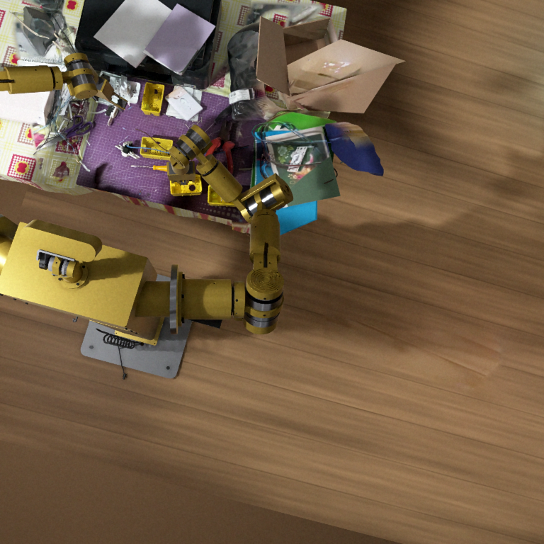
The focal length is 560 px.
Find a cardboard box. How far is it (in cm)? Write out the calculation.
Location: (316, 87)
Opposite edges: (257, 62), (393, 66)
Apparent size = sqrt((393 - 257)**2 + (66 - 62)**2) = 136 px
Actual size ~ 46.3 cm
Distance from the camera = focal length * actual size / apparent size = 560 * 46.3 / 136 = 190.6 cm
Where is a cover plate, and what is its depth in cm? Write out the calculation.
Location: (185, 103)
Opposite edges: (172, 91), (195, 115)
Apparent size = sqrt((195 - 172)**2 + (115 - 91)**2) = 33 px
Actual size ~ 12.0 cm
Distance from the camera = focal length * actual size / apparent size = 560 * 12.0 / 33 = 203.6 cm
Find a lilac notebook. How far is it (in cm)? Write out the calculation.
Location: (178, 41)
Opposite edges: (160, 26), (197, 52)
Apparent size = sqrt((197 - 160)**2 + (52 - 26)**2) = 45 px
Actual size ~ 15.1 cm
Distance from the camera = focal length * actual size / apparent size = 560 * 15.1 / 45 = 187.9 cm
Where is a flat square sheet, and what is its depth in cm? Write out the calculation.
Location: (132, 19)
Opposite edges: (115, 10), (152, 38)
Apparent size = sqrt((152 - 115)**2 + (38 - 10)**2) = 46 px
Actual size ~ 15.4 cm
Distance from the camera = focal length * actual size / apparent size = 560 * 15.4 / 46 = 187.5 cm
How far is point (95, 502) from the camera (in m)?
2.46
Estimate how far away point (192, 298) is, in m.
1.38
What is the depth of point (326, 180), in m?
1.96
